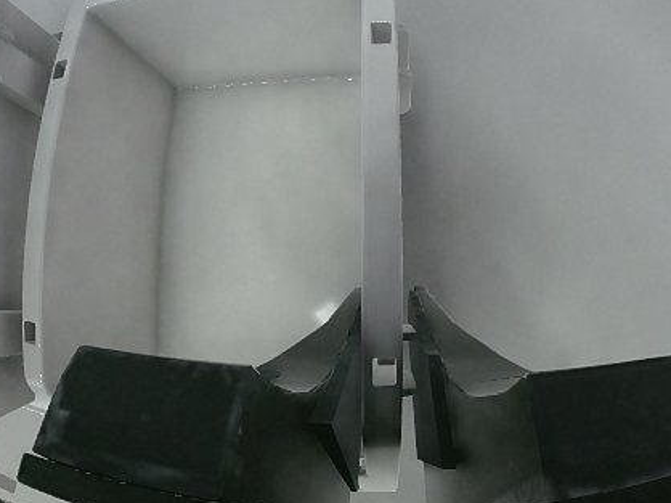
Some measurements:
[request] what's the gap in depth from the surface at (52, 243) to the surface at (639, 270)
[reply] 62 mm
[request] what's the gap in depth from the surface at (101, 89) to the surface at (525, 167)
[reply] 53 mm
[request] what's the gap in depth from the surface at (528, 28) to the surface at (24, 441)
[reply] 43 mm
